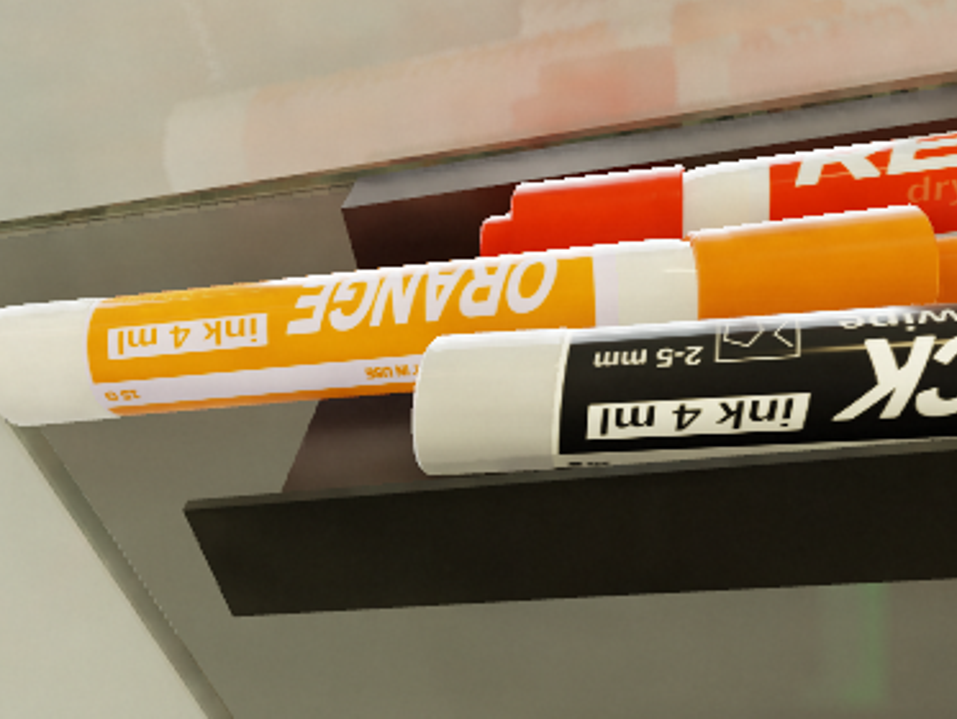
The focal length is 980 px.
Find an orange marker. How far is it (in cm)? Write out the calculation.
Location: (137, 353)
Opposite edges: (333, 275), (345, 397)
Span in pixels = √((345 − 333)² + (397 − 275)²) = 123 px
Physical span ≈ 1.7 cm
Distance from the camera = focal length × physical span ÷ span in pixels = 980 × 1.7 ÷ 123 = 13.5 cm
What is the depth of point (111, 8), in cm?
15.1
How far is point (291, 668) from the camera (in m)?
0.257
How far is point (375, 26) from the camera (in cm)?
14.9
